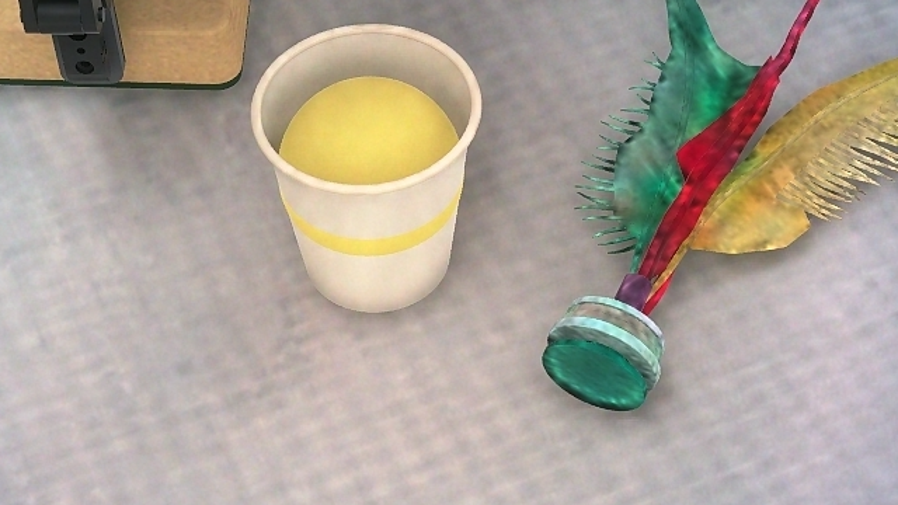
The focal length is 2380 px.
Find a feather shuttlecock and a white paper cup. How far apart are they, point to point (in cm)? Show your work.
Feather shuttlecock: pixel (719, 211), depth ~ 79.6 cm
White paper cup: pixel (300, 62), depth ~ 76.6 cm
Gap in the image plane ~ 14.6 cm
Depth gap = 79.6 - 76.6 = 3.0 cm
Straight-line distance = sqrt(gap in the image plane**2 + depth gap**2) = sqrt(14.6**2 + 3.0**2) = 14.9 cm
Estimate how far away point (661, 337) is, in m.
0.747
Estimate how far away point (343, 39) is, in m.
0.769
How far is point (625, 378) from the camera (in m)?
0.737
